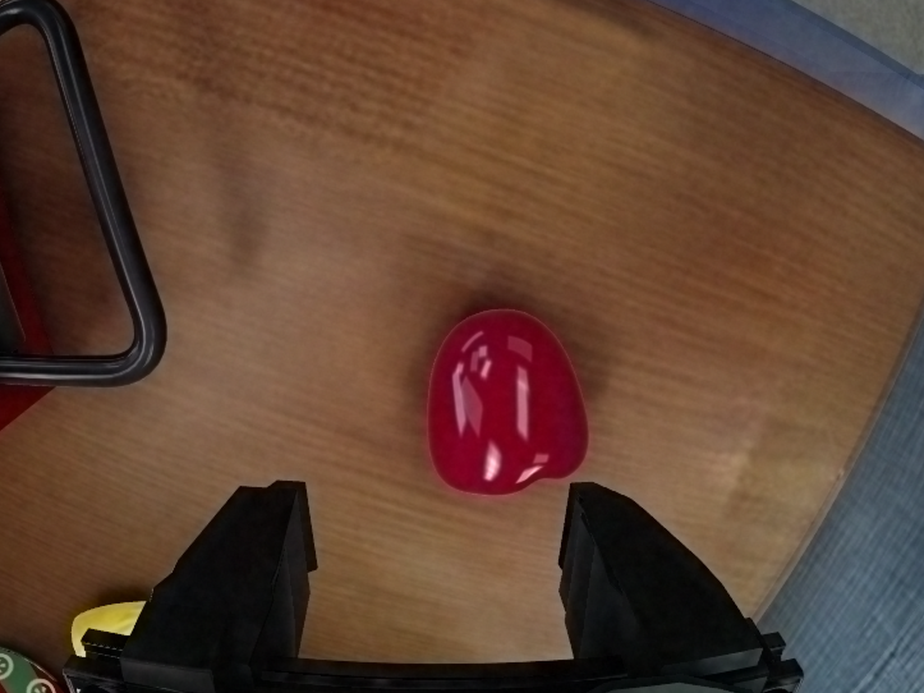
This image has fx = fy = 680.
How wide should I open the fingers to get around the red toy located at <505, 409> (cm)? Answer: About 4.0 cm across.
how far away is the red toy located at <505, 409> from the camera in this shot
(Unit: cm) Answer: Its depth is about 15.7 cm.
